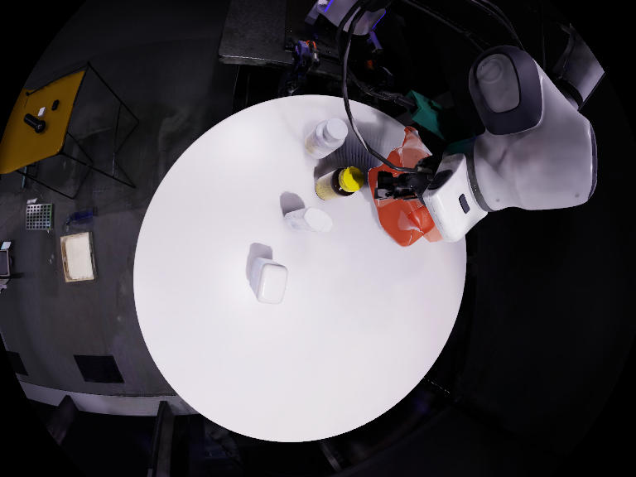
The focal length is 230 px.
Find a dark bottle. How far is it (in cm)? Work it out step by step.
Pixel: (329, 191)
Edges: (328, 173), (337, 198)
Apparent size = √((337 - 328)² + (198 - 173)²) = 27 px
Physical size ≈ 4.6 cm
Distance = focal length × physical size / apparent size = 230 × 4.6 / 27 = 39.2 cm
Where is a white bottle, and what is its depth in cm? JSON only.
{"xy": [312, 140], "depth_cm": 37.9}
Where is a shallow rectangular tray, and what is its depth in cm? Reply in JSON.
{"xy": [74, 266], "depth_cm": 88.8}
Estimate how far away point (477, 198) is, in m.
0.196
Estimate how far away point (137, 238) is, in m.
1.102
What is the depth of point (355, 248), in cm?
48.0
